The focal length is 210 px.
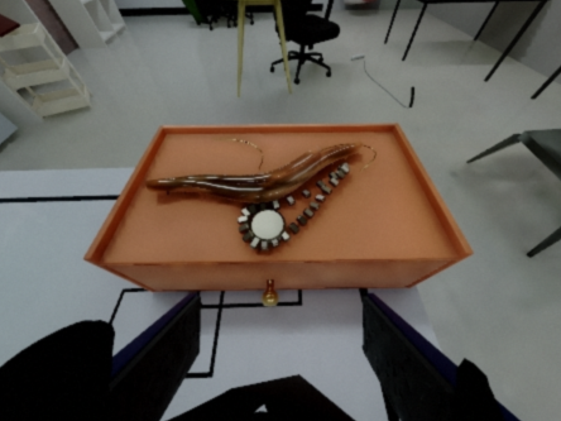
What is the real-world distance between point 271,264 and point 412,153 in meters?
0.157

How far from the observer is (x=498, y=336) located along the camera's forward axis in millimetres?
840

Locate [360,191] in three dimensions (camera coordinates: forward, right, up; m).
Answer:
(0.170, 0.066, 0.017)

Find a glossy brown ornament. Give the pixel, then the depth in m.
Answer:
(273, 180), 0.154 m

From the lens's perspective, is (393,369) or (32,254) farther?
(32,254)

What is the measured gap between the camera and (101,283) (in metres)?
0.211

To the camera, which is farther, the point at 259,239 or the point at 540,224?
the point at 540,224

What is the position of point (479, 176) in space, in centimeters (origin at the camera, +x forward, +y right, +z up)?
(129.9, 127.6, 22.7)

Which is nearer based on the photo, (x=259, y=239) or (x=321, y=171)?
(x=259, y=239)

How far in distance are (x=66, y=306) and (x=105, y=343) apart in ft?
0.899

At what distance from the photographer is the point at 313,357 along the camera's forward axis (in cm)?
17.5

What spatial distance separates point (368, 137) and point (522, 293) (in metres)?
1.283

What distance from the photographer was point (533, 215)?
3.721 feet

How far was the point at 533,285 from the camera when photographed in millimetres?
939

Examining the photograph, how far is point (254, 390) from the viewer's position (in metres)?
0.014

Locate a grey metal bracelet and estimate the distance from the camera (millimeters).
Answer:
(260, 229), 144 millimeters

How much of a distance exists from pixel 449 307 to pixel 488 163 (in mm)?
1100

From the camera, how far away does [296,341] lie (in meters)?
0.181

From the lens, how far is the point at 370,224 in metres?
0.153
